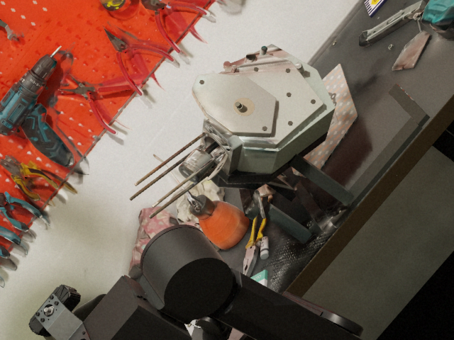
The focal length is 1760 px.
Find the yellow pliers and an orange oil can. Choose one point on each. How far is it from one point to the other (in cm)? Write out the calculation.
Yellow pliers: pixel (25, 170), depth ≈ 367.4 cm
Orange oil can: pixel (227, 231), depth ≈ 363.0 cm
Offset across the image ≈ 44.1 cm
Depth offset = 367.4 − 363.0 = 4.4 cm
Straight-line distance = √(offset across the image² + depth offset²) = √(44.1² + 4.4²) = 44.3 cm
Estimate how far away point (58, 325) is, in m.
2.872
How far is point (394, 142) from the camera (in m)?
3.399
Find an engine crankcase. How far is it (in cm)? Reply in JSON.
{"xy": [281, 100], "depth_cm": 327.6}
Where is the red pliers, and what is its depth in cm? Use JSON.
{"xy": [78, 91], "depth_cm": 364.8}
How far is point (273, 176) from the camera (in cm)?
333.5
